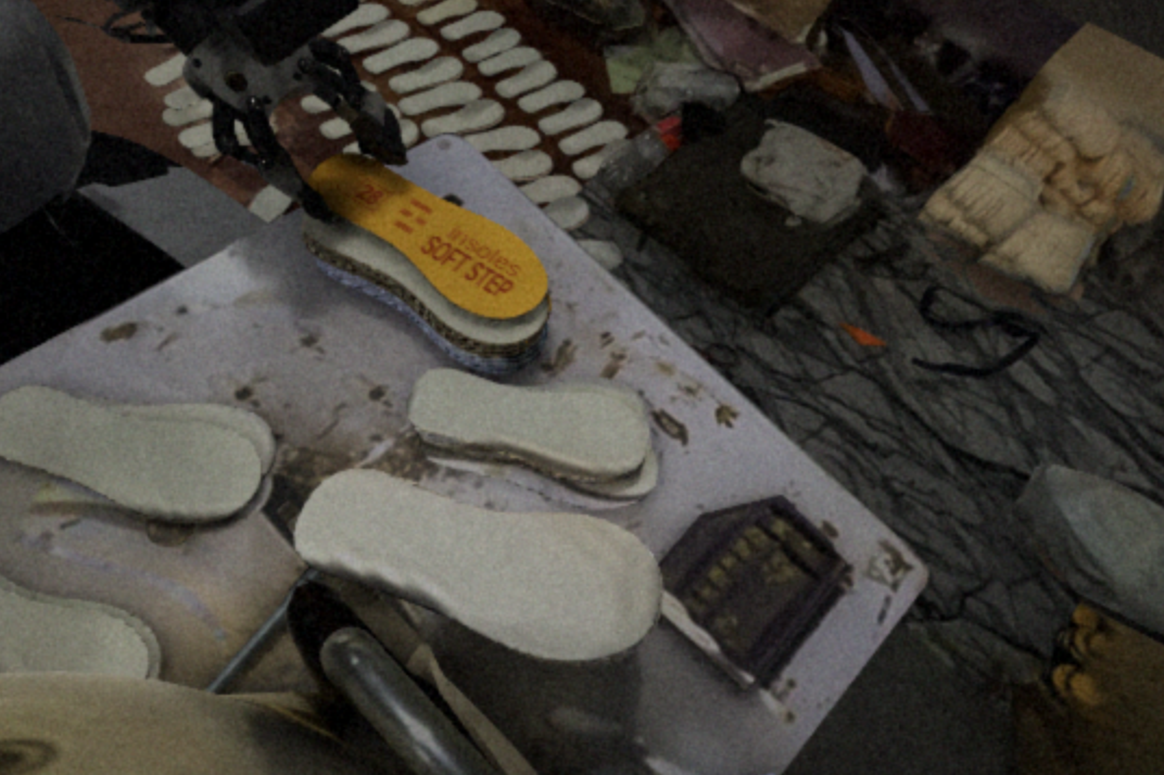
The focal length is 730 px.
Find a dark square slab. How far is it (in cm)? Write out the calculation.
Location: (702, 222)
Edge pixels: (699, 141), (813, 266)
Size in the image = sqrt((813 - 699)^2 + (266 - 141)^2) = 169 px
Actual size: about 38.1 cm
Distance from the camera = focal length * actual size / size in the image = 730 * 38.1 / 169 = 164.6 cm
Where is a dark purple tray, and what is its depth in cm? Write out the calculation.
Location: (748, 556)
Edge pixels: (687, 642), (803, 515)
Size in the image = sqrt((803 - 687)^2 + (642 - 515)^2) = 172 px
Actual size: about 13.0 cm
Distance from the camera = focal length * actual size / size in the image = 730 * 13.0 / 172 = 55.2 cm
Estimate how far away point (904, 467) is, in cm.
150.2
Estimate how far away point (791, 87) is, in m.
1.761
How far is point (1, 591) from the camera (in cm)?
43.4
